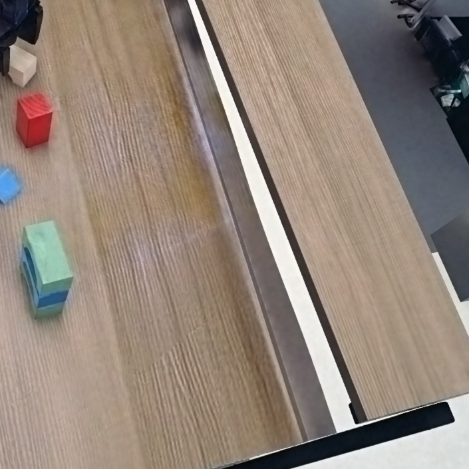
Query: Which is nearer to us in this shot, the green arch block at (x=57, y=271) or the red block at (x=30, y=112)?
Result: The green arch block
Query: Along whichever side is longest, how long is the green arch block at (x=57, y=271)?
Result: 2.6 in
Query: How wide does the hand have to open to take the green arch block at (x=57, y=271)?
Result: 1.2 in
